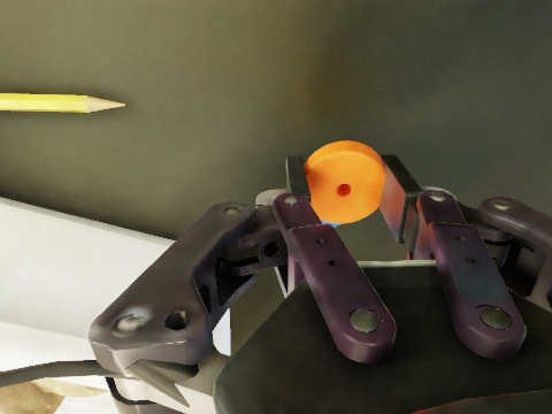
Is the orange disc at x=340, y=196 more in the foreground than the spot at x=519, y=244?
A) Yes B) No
B) No
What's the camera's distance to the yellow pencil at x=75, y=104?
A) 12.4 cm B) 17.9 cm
B) 17.9 cm
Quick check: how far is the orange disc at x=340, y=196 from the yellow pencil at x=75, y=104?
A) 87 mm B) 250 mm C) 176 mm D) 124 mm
D) 124 mm
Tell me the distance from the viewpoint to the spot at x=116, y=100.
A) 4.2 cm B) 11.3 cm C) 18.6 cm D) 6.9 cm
C) 18.6 cm
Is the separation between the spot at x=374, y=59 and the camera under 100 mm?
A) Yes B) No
B) No
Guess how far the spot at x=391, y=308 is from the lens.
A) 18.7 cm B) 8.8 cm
B) 8.8 cm
